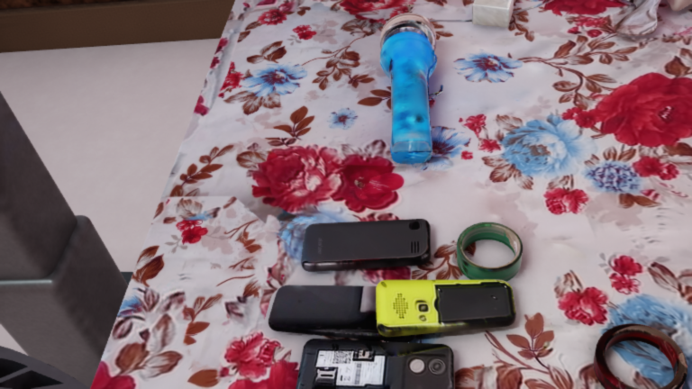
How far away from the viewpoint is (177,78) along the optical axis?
2.196 metres

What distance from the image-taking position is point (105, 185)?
1.838 meters

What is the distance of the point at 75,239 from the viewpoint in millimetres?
791

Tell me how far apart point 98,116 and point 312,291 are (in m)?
1.802

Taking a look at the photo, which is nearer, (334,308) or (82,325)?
(334,308)

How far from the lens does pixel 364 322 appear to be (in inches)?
18.74

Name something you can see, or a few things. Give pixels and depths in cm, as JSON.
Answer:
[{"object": "green tape roll", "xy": [510, 268], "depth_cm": 48.8}, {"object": "yellow phone", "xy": [433, 298], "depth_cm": 47.3}, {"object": "blue flashlight housing", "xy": [411, 57], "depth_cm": 65.9}]

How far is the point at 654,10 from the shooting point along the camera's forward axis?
705 mm

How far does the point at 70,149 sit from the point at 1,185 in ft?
4.622

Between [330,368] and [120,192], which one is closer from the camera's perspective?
[330,368]

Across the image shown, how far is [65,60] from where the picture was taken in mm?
2372

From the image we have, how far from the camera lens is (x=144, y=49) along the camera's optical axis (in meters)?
2.363

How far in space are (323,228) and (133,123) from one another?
5.421 ft

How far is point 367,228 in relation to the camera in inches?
21.28

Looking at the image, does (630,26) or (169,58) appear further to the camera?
(169,58)

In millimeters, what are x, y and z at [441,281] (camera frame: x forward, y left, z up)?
(483, -73, -66)

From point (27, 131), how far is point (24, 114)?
103 mm

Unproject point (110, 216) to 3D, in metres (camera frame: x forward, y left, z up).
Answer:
(1.741, 0.648, -0.061)
